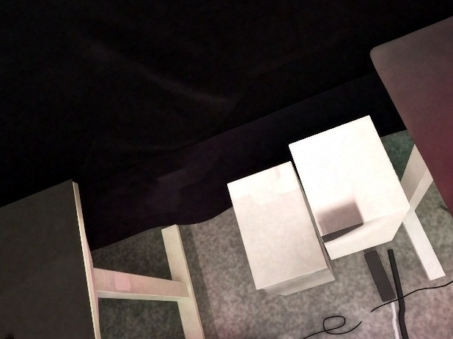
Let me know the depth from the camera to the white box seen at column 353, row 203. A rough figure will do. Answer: 1.2 m, roughly.
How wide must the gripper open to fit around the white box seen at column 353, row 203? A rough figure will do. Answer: It's about 0.3 m across.
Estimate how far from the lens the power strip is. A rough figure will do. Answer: About 1.7 m.
